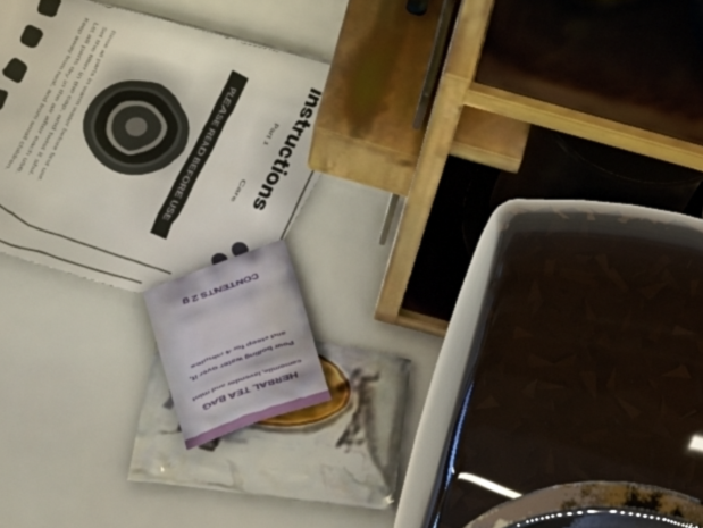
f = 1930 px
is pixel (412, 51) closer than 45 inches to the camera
Yes.
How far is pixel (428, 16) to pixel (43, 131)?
7.8 inches.
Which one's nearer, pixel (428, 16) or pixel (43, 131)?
Pixel (428, 16).
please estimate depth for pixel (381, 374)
31.3 inches.
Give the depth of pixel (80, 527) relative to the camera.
29.8 inches.
